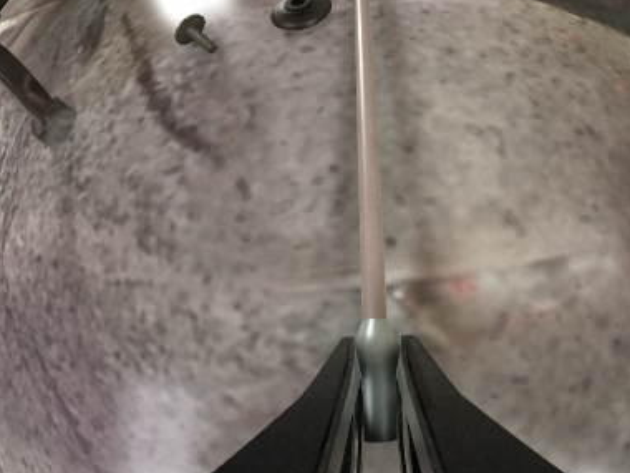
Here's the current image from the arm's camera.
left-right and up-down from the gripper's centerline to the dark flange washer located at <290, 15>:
left by 2 inches; up by 4 inches
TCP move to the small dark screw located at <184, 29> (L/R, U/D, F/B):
left by 4 inches; up by 4 inches; forward by 4 inches
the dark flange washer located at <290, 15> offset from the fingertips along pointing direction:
4 inches
